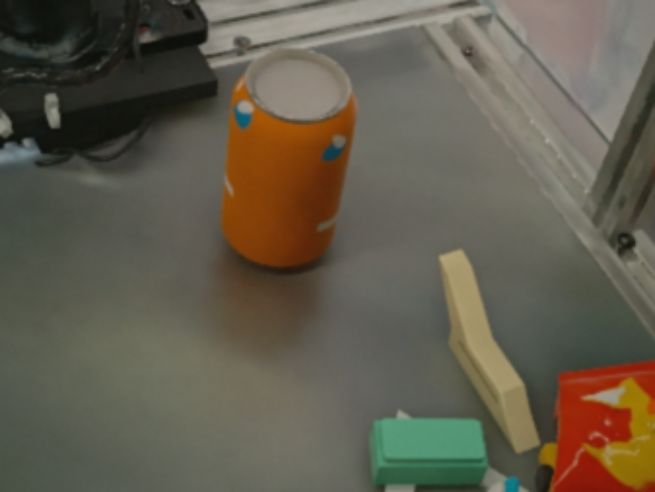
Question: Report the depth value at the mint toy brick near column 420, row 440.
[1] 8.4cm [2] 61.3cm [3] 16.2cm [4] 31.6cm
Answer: 2

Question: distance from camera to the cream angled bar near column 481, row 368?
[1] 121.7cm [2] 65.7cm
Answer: 2

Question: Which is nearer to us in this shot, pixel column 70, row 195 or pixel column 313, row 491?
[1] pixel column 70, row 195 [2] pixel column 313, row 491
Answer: 2

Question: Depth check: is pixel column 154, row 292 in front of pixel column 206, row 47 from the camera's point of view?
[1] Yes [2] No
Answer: 1

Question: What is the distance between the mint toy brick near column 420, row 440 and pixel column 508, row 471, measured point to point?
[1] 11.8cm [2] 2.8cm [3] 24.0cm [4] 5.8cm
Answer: 4

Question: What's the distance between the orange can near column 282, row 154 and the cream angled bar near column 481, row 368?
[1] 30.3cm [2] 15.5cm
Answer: 2

